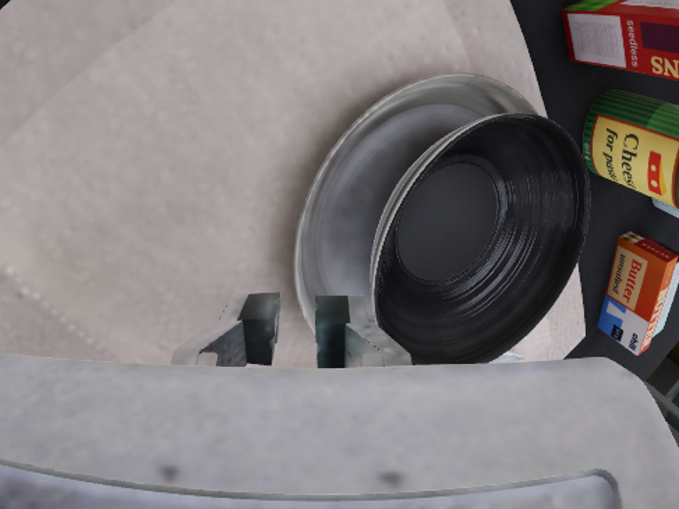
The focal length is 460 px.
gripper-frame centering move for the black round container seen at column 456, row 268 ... Right: 3.4in / down: 1.3in.
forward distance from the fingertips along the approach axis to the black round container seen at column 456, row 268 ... 3.6in.
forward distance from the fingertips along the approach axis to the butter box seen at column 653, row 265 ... 5.3in.
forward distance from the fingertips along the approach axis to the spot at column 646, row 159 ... 3.6in.
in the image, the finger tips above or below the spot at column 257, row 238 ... Below.
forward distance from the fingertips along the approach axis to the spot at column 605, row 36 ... 3.9in.
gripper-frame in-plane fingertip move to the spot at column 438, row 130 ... Right: 2.6in / up: 1.9in.
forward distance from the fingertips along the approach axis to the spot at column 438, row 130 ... 3.4in.
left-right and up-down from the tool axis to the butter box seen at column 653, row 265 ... Right: 10.9in / down: 2.1in.
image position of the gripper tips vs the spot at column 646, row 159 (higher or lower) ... Lower.
